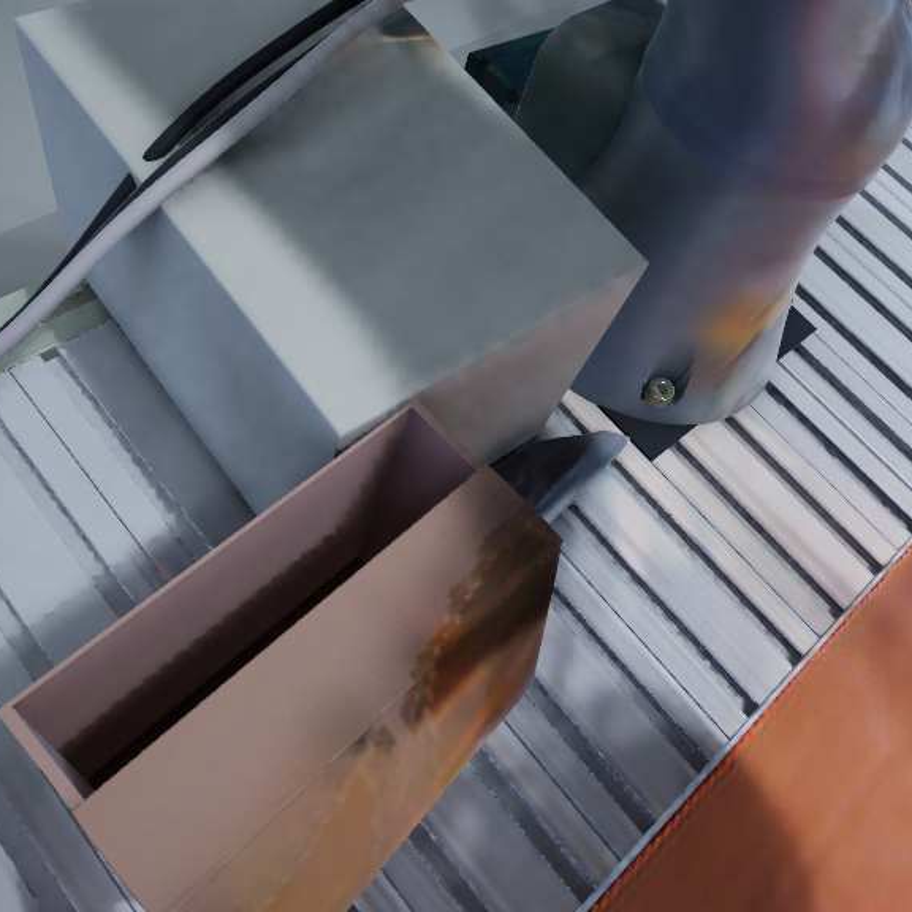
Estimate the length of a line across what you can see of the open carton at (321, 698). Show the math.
True size: about 17.1 cm
Opposite edges: (104, 860), (552, 527)
Size in pixels = sqrt((552 - 104)^2 + (860 - 527)^2) = 558 px
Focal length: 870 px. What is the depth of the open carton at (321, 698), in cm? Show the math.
Depth = focal length * true size / size in pixels = 870 * 17.1 / 558 = 26.7 cm
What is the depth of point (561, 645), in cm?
46.1
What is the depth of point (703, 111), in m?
0.404
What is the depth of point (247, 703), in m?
0.260
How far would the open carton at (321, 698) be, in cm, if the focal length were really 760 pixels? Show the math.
Depth = focal length * true size / size in pixels = 760 * 17.1 / 558 = 23.3 cm
